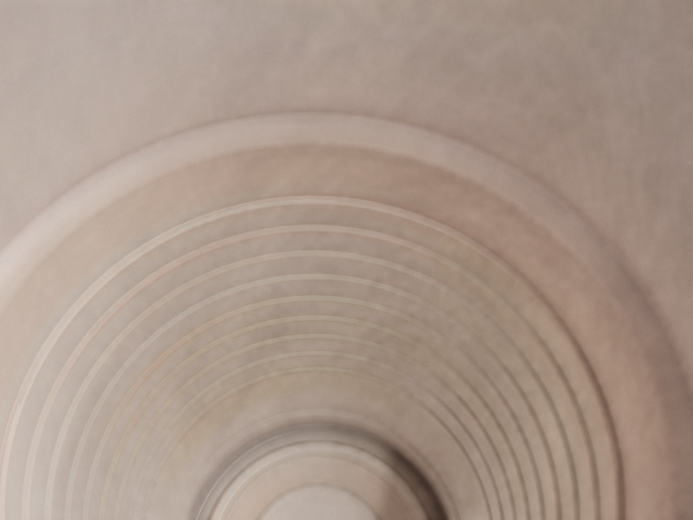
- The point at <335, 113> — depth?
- 95mm.
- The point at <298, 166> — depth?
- 100mm.
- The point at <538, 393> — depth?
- 104mm.
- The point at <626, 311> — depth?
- 82mm.
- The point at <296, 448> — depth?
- 158mm.
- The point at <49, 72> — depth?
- 76mm.
